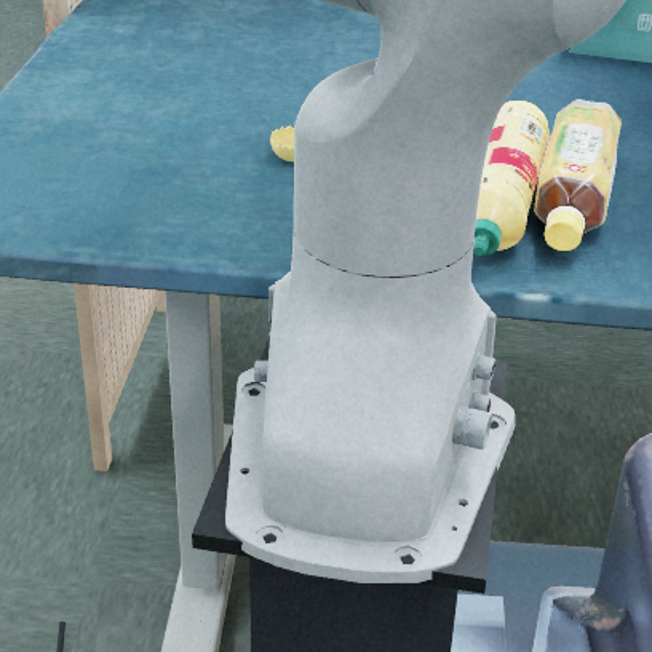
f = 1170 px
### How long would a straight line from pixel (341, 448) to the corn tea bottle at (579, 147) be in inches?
About 18 inches, straight-line.

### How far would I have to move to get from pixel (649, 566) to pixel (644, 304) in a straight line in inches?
Somewhere around 11 inches.

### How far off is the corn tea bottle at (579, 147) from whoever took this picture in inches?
Estimated at 39 inches.

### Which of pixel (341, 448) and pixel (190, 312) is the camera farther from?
Probably pixel (190, 312).

